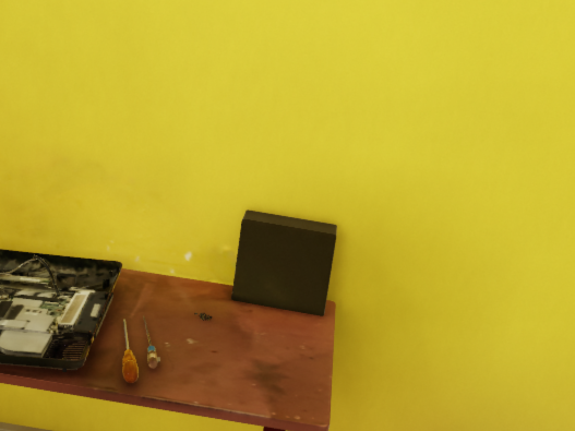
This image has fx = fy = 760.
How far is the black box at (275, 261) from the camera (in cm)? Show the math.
Real span ≈ 18.2 cm
Edge pixels: (236, 255), (330, 270)
Apparent span = √((330 − 236)² + (270 − 255)²) = 95 px
Distance from the camera = focal length × real span ÷ apparent span = 760 × 18.2 ÷ 95 = 145.6 cm
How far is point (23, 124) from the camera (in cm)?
149.5
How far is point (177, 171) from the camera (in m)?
1.50
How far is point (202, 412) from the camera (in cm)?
114.1
